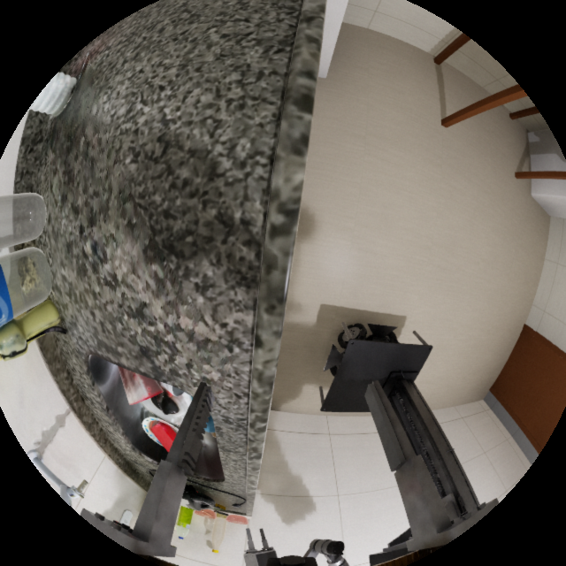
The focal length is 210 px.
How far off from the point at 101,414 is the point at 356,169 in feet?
4.596

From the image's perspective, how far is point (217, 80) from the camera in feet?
0.473

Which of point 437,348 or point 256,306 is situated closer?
point 256,306

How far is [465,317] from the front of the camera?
117.7 centimetres

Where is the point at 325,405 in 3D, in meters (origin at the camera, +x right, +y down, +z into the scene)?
(0.231, 0.660, 1.000)

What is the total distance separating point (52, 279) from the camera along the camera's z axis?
8.74 inches

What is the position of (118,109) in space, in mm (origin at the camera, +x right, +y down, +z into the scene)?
(-209, -221, 146)

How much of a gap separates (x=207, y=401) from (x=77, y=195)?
0.322 m

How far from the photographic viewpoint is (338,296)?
1.150 meters

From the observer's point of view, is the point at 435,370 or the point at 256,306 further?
the point at 435,370

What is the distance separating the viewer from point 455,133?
0.793 meters

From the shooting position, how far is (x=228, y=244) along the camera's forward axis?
0.200 meters

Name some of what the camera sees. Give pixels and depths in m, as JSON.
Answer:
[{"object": "yellow bottle", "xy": [49, 317], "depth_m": 0.214}]

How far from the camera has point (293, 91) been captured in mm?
142

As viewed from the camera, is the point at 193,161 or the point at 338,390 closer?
the point at 193,161

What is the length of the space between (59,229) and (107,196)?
140 millimetres

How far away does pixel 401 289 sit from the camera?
1.126 meters

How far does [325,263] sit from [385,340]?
21.62 inches
